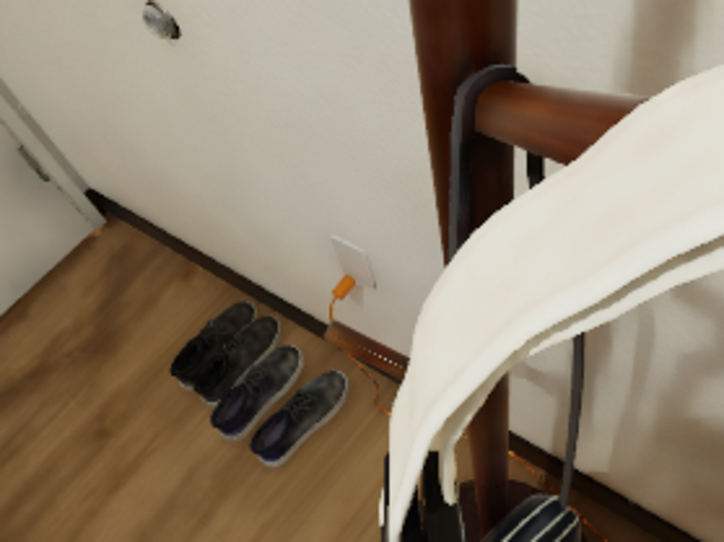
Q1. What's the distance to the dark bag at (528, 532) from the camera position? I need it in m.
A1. 0.663

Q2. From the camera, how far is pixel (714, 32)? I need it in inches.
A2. 16.2

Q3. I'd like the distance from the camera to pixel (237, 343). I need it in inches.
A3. 60.1

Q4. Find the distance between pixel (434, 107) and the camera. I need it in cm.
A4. 23.6

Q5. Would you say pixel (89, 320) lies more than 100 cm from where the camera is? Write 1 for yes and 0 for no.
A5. 1

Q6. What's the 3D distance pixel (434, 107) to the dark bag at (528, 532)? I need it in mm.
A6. 573

